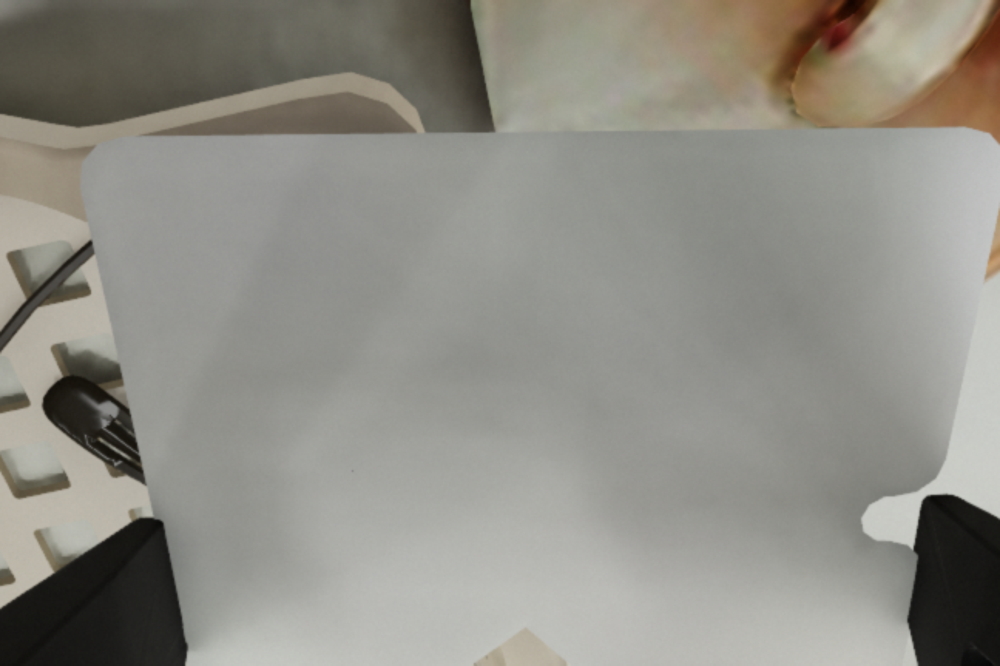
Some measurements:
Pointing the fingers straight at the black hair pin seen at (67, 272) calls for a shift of 2.3 in left and 0.2 in up.
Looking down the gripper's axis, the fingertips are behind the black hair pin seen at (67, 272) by 2.1 in.
